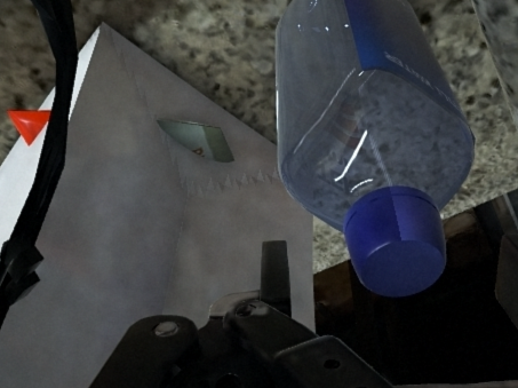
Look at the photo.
To aim at the water bottle at column 351, row 92, where should the TCP go, across and up or down?
[A] left 0.01 m and up 0.05 m [B] left 0.01 m and down 0.05 m
[A] left 0.01 m and up 0.05 m
am i left of the point at column 484, row 87
[A] Yes [B] No
[A] Yes
How far must the arm move sideways so the gripper is aligned with the point at column 457, row 54?
[A] left 0.07 m [B] right 0.07 m
[B] right 0.07 m
What is the remaining forward travel for the fingers to reach the water bottle at column 351, row 92 (metres)? A rough figure will do.
0.03 m
